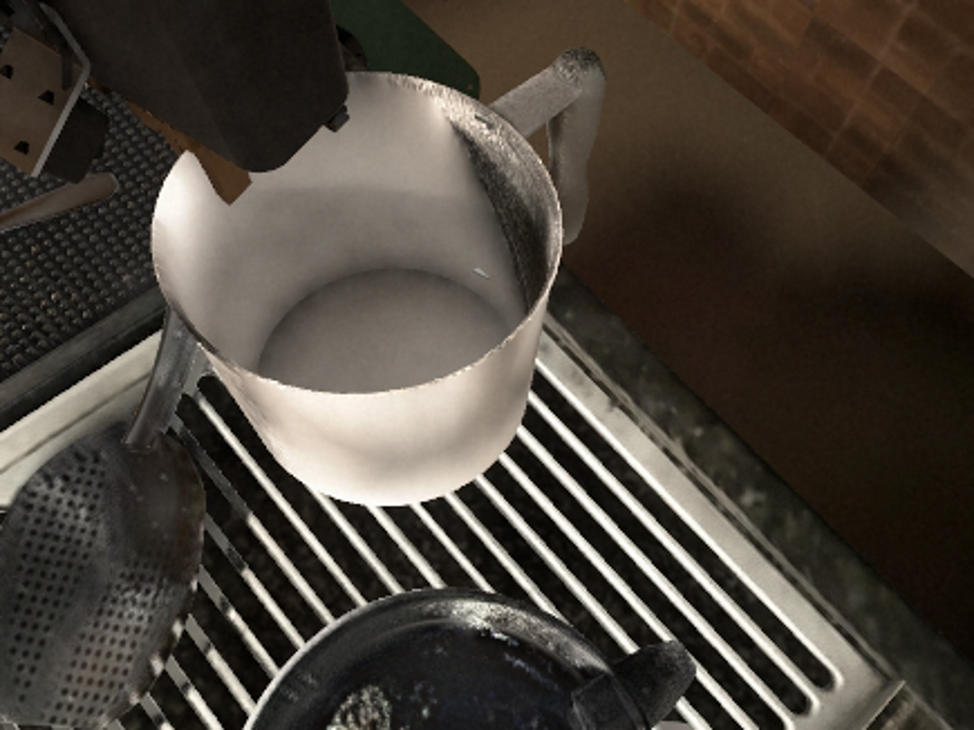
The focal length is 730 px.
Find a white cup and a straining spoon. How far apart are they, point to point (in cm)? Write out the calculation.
White cup: pixel (348, 251), depth ≈ 38.6 cm
Straining spoon: pixel (86, 513), depth ≈ 36.5 cm
Offset in the image plane ≈ 18.4 cm
Depth offset = 38.6 − 36.5 = 2.1 cm
Total distance = √(offset in the image plane² + depth offset²) = √(18.4² + 2.1²) = 18.5 cm
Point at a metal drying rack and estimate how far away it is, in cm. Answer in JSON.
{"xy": [834, 719], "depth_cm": 35.7}
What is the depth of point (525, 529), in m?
0.381
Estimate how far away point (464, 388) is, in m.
0.261
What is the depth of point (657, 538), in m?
0.385
